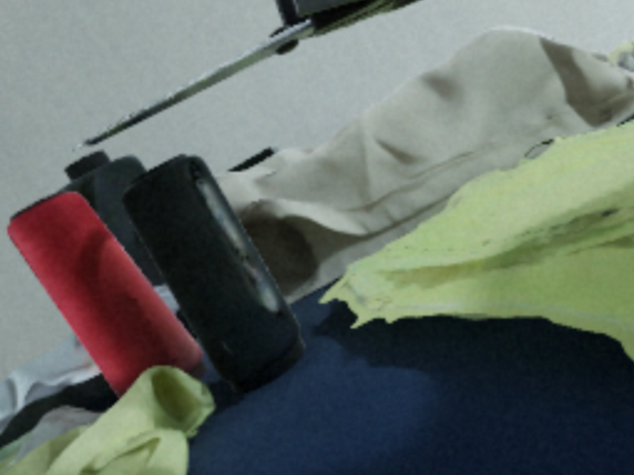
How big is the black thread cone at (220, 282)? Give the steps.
Real span ≈ 12.2 cm
Edge pixels: (154, 166), (275, 379)
Span in the image = √((275 - 154)² + (379 - 166)²) = 245 px
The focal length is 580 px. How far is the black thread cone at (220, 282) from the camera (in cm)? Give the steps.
Depth = focal length · real span / span in the image = 580 · 12.2 / 245 = 28.9 cm
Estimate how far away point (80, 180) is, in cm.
42.8
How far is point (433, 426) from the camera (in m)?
0.192
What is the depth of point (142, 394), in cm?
27.9
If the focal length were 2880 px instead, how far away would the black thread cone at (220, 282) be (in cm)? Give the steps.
Depth = focal length · real span / span in the image = 2880 · 12.2 / 245 = 143.4 cm
